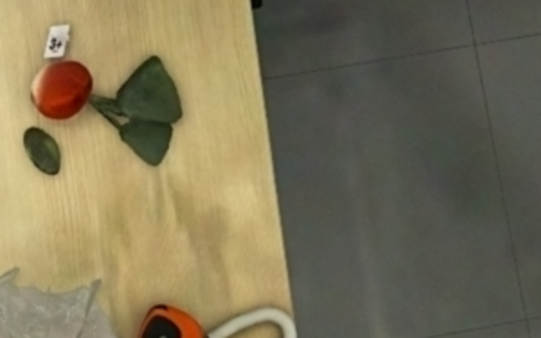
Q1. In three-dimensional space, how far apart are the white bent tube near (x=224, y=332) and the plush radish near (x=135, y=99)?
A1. 1.1 ft

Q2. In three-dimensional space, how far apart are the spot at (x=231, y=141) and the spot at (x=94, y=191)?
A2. 0.6 ft

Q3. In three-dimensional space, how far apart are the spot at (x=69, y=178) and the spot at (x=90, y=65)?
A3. 0.5 ft

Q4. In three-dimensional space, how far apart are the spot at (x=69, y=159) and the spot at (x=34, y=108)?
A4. 0.3 ft

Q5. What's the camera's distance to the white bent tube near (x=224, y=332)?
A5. 5.2 ft

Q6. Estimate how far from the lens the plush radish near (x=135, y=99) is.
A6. 5.3 ft

